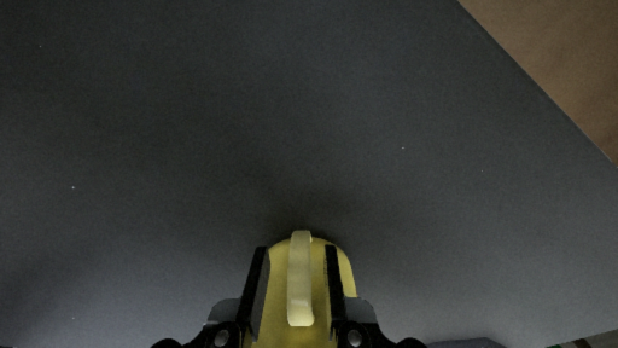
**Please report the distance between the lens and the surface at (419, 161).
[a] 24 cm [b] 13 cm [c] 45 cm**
b

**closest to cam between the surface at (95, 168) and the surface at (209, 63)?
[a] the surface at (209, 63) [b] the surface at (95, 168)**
a

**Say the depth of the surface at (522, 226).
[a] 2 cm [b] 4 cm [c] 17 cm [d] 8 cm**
c

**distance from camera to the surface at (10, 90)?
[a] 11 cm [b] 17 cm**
a

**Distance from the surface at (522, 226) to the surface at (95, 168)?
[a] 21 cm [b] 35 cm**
b

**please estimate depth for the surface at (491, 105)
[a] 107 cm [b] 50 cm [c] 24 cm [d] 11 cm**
d

